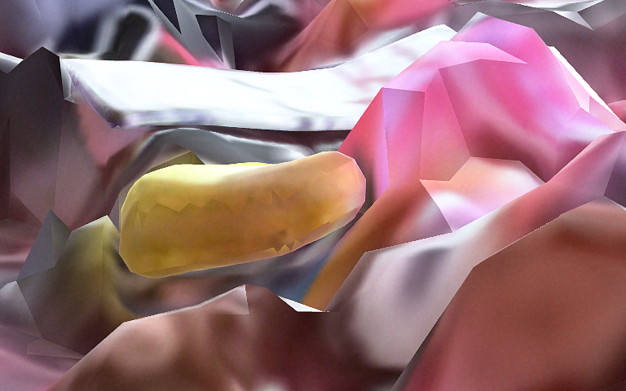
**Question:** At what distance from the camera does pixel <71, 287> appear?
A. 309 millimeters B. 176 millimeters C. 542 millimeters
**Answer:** A

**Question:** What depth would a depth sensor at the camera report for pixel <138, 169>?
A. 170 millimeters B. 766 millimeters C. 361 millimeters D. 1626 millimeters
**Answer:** C

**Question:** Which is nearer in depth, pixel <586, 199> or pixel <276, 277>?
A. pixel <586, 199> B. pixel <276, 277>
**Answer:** A

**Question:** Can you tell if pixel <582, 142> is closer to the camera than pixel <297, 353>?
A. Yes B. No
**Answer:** B

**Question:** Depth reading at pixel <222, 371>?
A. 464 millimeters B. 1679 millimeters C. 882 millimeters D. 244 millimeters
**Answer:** D

